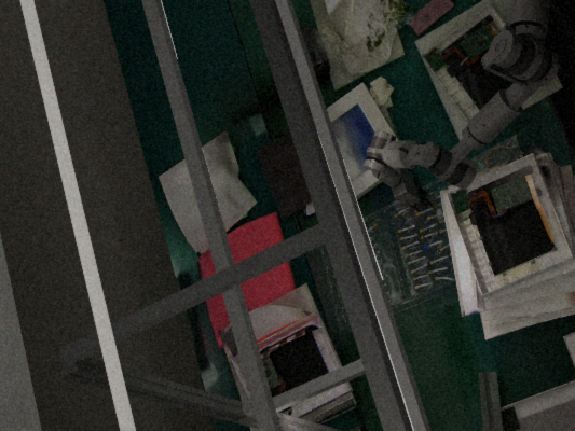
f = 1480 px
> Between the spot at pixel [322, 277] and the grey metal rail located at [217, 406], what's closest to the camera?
grey metal rail located at [217, 406]
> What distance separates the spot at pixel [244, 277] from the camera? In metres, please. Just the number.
2.83
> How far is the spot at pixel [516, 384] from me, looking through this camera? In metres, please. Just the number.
4.04
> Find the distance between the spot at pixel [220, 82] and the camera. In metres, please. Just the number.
4.76
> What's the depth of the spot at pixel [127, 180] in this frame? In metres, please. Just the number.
5.73
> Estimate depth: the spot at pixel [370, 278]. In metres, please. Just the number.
3.59
